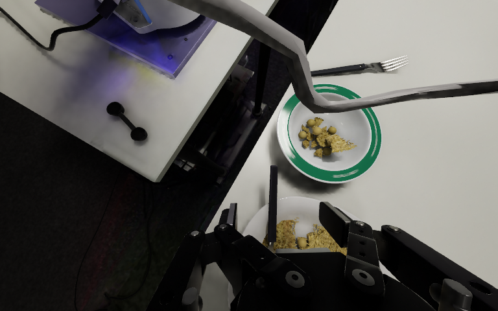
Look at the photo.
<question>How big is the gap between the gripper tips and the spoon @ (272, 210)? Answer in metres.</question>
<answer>0.059</answer>
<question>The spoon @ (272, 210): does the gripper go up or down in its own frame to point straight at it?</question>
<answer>down</answer>
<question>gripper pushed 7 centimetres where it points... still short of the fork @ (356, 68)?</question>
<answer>yes</answer>
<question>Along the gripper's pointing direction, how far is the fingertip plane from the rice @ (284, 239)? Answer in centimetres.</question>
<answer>6.6</answer>
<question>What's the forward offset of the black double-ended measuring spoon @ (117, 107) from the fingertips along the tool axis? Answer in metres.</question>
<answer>0.127</answer>
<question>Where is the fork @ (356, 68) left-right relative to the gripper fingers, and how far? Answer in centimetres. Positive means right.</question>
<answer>18.9</answer>
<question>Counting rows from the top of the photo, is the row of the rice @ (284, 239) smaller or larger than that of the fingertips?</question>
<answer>larger</answer>
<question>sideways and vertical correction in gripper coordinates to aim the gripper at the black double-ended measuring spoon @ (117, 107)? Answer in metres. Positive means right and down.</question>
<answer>[-0.257, -0.124]</answer>
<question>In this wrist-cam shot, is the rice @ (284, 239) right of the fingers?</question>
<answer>yes</answer>
